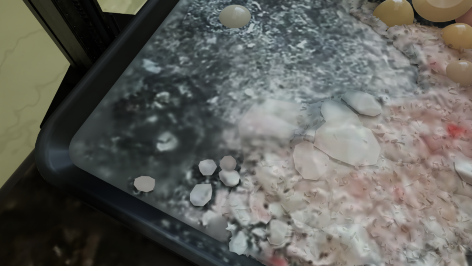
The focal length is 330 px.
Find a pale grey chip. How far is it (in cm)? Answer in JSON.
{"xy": [196, 197], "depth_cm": 22.7}
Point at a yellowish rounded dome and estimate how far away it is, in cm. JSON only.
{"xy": [400, 8], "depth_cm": 28.2}
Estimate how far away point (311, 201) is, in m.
0.22
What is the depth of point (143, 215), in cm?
21.7
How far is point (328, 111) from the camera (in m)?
0.25
